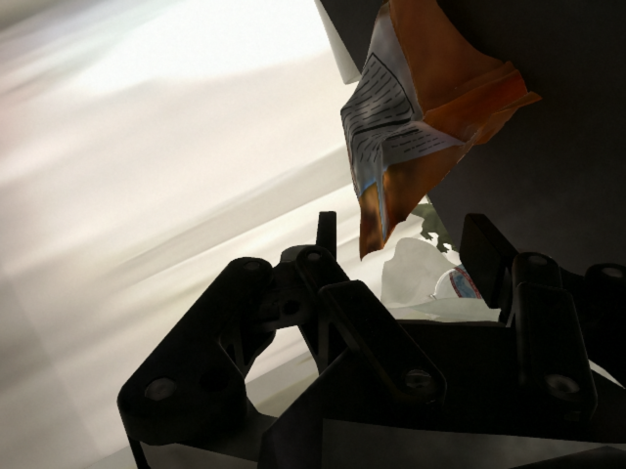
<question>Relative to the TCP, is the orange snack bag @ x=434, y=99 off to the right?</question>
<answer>Yes.</answer>
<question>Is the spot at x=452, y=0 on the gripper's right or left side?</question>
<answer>right</answer>
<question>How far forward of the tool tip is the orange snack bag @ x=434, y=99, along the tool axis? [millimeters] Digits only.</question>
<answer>20</answer>
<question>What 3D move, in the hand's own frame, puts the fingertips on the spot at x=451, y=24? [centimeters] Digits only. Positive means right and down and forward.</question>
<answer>2.1, -7.9, 3.5</answer>
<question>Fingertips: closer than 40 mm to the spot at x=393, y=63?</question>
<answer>No.</answer>
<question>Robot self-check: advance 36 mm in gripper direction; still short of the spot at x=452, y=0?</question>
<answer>Yes.</answer>
